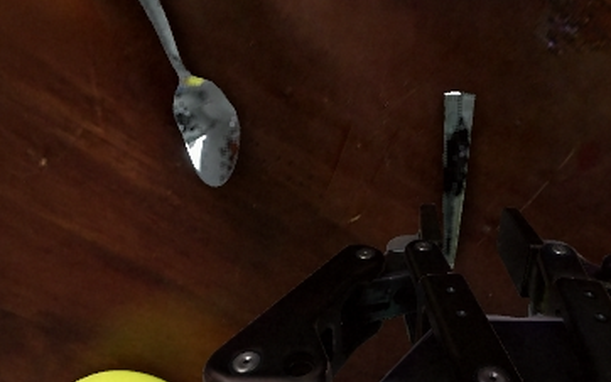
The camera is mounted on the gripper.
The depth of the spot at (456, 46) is 17.1 cm.
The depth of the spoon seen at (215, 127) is 21.7 cm.
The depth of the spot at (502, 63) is 16.8 cm.
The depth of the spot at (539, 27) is 15.7 cm.
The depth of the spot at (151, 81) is 21.9 cm.
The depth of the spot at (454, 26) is 16.8 cm.
